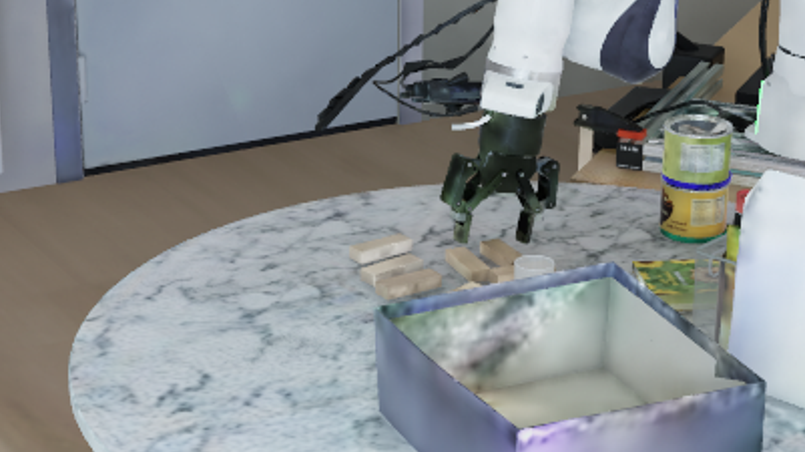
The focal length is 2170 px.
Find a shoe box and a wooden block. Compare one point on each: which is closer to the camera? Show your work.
Shoe box: at (571, 432), depth ≈ 193.7 cm
Wooden block: at (392, 246), depth ≈ 257.7 cm
Compare the depths: 193.7 < 257.7
Closer to the camera: shoe box
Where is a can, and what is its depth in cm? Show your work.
Pixel: (705, 221)
Opposite edges: (660, 204), (726, 210)
Apparent span = √((726 - 660)² + (210 - 204)²) = 66 px
True span ≈ 8.1 cm
Distance from the camera = focal length × true span / apparent span = 2170 × 8.1 / 66 = 266.3 cm
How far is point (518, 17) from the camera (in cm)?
244.2
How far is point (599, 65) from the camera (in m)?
2.511
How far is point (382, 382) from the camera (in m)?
2.168
